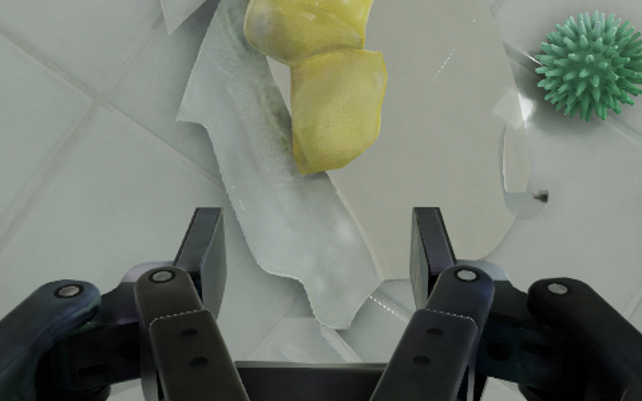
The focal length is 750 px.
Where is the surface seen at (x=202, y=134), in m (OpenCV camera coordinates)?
(-0.048, -0.027, 0.308)

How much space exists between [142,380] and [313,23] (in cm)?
16.1

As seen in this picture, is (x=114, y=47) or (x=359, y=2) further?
(x=114, y=47)

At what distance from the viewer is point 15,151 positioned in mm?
309

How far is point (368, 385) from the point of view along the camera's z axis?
13.3 cm

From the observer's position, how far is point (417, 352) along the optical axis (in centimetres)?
13.1

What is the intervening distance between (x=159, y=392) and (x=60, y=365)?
0.03 meters

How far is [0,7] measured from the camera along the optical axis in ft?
1.03

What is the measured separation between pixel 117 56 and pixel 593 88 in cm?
18.9

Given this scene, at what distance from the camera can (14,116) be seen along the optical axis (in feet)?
1.02

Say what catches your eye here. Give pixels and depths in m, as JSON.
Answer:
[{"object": "green spiky ball", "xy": [578, 62], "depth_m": 0.273}]

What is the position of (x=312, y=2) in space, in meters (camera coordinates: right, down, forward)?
(-0.003, -0.074, 0.277)

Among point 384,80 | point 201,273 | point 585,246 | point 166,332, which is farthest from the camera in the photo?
point 585,246

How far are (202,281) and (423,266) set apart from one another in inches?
2.06

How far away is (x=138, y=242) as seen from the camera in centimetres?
30.5

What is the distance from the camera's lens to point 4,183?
308 millimetres

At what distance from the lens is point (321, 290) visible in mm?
290

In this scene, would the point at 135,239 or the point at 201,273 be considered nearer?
the point at 201,273
